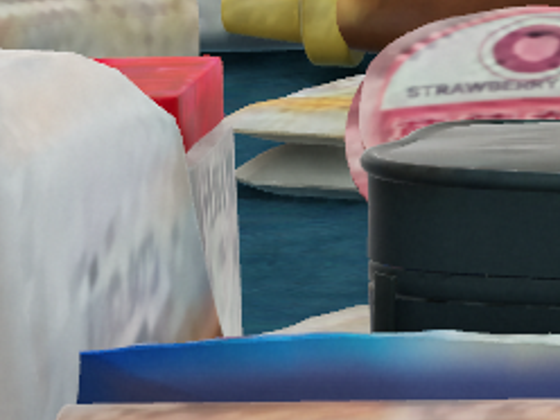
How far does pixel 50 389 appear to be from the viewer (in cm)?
129.7

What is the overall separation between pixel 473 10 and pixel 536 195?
61.4 centimetres

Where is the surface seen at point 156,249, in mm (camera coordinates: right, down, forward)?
(-24, 8, 1319)

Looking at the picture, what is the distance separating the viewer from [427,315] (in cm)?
127.5

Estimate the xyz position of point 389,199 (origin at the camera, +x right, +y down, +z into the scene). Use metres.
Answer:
(0.021, -0.002, 1.279)

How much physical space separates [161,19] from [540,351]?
0.624m

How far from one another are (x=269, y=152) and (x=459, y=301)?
17.50 inches

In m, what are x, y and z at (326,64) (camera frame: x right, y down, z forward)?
(0.013, -0.042, 1.913)

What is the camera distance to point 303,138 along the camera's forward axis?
1.696 m

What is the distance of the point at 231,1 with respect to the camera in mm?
1920

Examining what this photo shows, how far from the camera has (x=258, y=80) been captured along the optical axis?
75.41 inches

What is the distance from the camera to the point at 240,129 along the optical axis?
1.698 meters

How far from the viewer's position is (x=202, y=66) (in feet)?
4.634

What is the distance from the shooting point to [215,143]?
4.602 ft

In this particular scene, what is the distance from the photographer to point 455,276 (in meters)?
1.272
